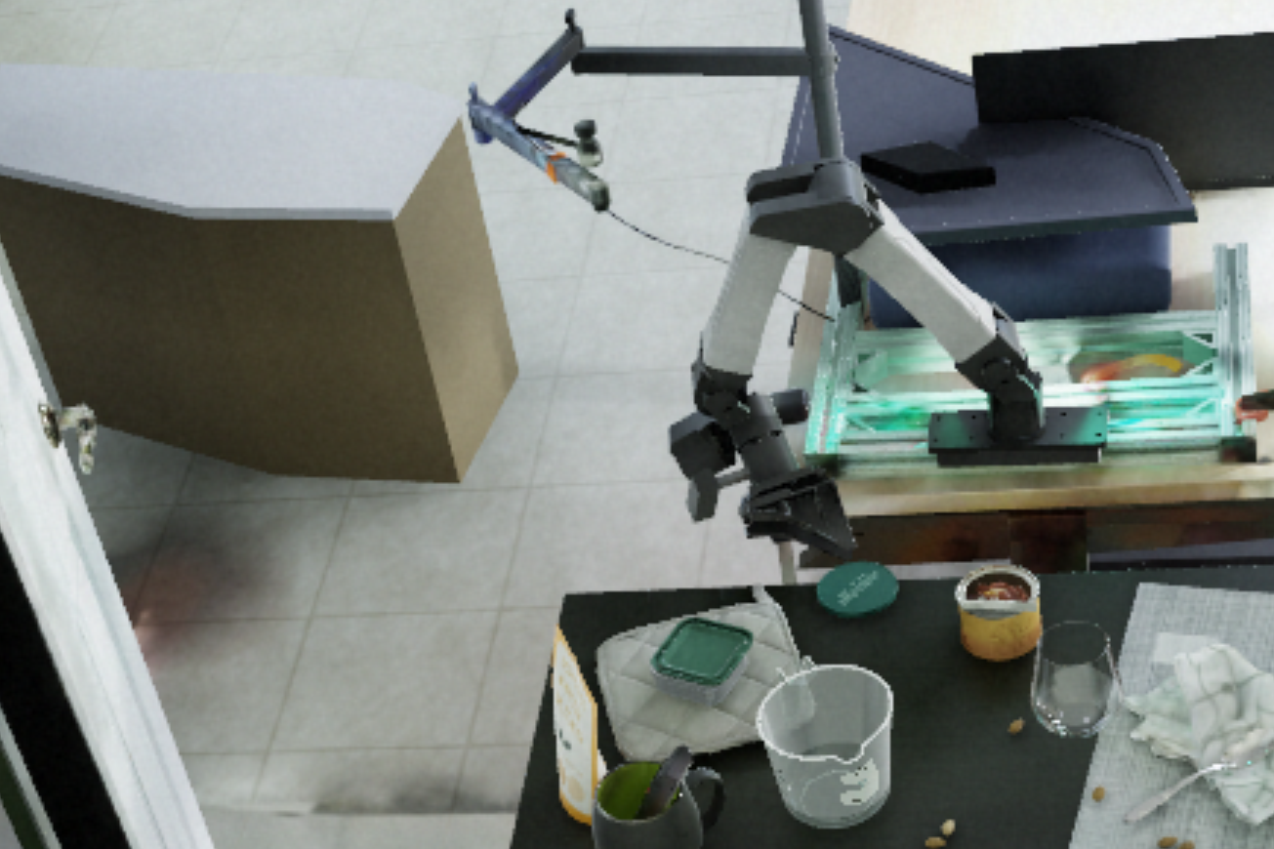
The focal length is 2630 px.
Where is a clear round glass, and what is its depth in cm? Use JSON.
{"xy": [1058, 692], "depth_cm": 258.4}
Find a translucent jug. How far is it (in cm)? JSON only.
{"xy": [847, 774], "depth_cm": 253.6}
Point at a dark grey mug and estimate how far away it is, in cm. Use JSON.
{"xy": [657, 847], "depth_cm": 252.1}
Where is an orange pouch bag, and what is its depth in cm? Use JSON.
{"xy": [575, 709], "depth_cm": 260.5}
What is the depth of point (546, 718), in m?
2.80
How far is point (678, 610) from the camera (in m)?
2.90
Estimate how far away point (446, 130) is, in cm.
420.0
